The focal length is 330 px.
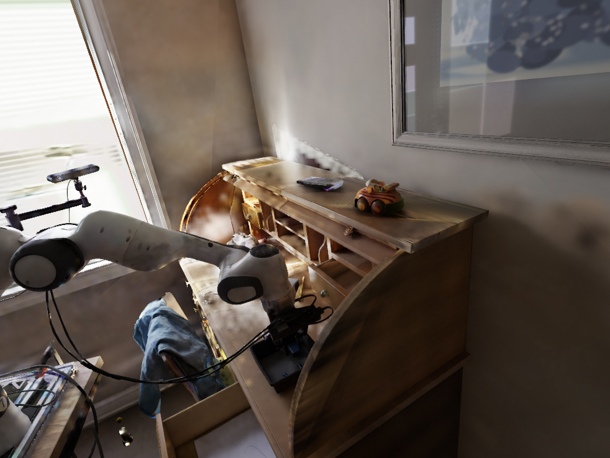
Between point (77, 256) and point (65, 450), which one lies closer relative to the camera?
point (77, 256)

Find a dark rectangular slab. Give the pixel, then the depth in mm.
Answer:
(311,183), 1050 mm

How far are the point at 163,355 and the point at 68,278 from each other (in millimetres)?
439

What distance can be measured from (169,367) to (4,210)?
779 mm

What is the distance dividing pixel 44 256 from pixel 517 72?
0.955m

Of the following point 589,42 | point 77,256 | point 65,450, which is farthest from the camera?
point 65,450

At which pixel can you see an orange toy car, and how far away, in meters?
(391, 199), 0.761 meters

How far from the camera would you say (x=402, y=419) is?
0.850 metres

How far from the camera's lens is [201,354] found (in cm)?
111.9

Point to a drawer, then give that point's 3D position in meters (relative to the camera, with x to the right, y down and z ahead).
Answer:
(181, 442), at (-0.348, 0.603, 0.942)

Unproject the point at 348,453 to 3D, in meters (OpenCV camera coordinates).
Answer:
(0.102, 0.521, 0.772)

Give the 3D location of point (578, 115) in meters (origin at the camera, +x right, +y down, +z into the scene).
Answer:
(0.460, -0.190, 0.551)

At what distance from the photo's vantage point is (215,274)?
4.951ft

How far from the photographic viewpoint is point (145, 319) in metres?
1.177

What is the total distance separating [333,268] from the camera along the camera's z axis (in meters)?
1.025

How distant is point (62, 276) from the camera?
659mm

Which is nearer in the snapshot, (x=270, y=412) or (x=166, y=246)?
(x=166, y=246)

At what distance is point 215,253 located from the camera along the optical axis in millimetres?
888

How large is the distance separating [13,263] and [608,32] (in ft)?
3.513

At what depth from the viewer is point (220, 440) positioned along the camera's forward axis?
933mm
